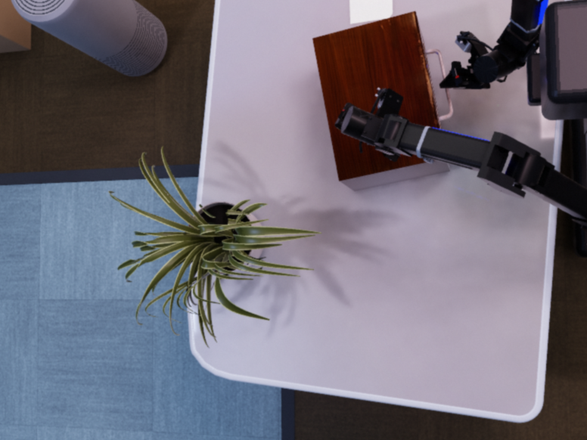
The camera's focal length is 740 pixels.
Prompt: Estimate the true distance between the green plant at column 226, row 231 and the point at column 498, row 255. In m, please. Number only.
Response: 0.68

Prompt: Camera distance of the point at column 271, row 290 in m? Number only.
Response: 1.99

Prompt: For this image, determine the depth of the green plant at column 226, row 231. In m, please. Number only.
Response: 1.82

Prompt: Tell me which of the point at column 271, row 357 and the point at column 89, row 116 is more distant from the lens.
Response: point at column 89, row 116

